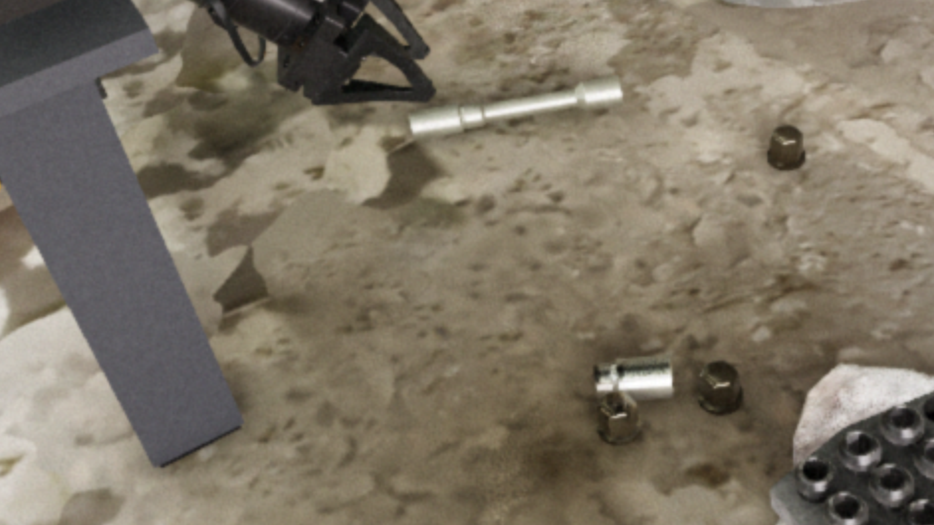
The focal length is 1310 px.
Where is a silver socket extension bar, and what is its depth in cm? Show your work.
Position in the image: (591, 88)
Edge pixels: (410, 125), (620, 89)
Apparent size = sqrt((620 - 410)**2 + (125 - 89)**2) = 213 px
Actual size ~ 15.1 cm
Depth = focal length * actual size / apparent size = 1310 * 15.1 / 213 = 92.9 cm
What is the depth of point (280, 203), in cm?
91.4
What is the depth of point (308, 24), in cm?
84.1
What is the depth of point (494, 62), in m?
1.00
